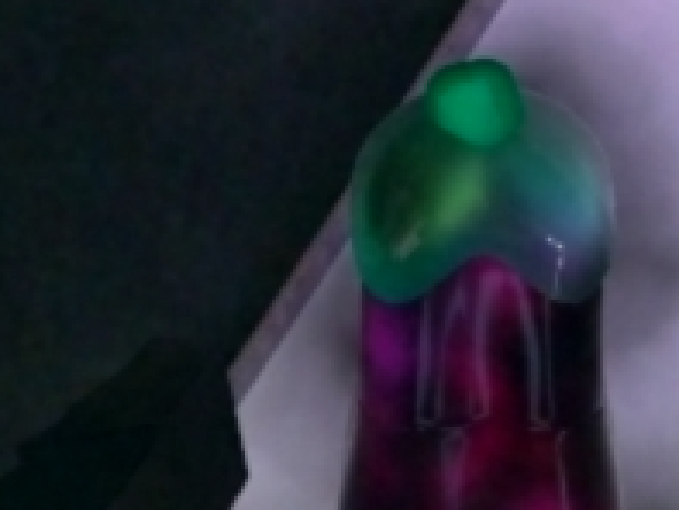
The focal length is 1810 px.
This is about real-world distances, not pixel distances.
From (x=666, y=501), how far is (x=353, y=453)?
5.6cm

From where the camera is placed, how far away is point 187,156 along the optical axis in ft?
0.745

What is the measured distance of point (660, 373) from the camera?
23.2cm

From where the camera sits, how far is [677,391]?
0.233 metres

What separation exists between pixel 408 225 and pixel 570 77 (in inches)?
1.25

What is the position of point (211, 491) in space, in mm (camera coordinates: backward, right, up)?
(-203, -14, -26)

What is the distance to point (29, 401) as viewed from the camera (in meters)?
0.252

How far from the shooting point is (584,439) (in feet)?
0.666

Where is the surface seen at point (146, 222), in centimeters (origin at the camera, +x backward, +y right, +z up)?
(-23.3, -2.5, 0.4)

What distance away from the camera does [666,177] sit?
215 mm

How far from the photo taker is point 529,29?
0.670ft

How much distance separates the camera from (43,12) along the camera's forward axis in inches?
8.52

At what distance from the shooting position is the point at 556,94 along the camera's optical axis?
0.685 ft

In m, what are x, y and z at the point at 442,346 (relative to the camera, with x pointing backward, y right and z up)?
(-0.197, 0.011, -0.010)

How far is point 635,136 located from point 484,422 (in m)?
0.039

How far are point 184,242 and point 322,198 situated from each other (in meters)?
0.019
